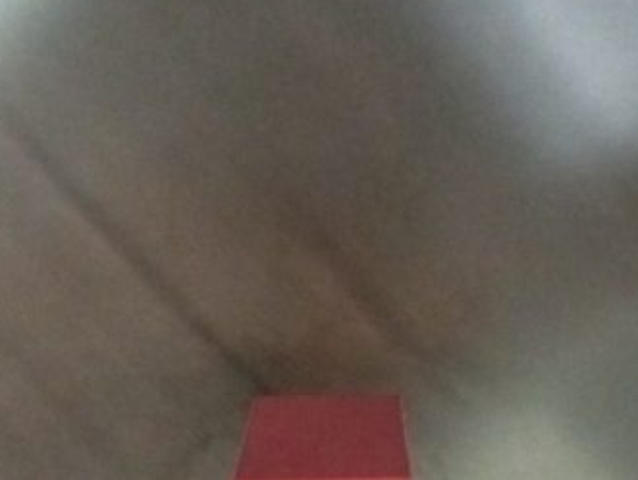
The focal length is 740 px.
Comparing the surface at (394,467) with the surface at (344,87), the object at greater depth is the surface at (344,87).
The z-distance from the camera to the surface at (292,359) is 18 cm.
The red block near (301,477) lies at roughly 12 cm from the camera.
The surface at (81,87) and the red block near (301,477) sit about 10 cm from each other.
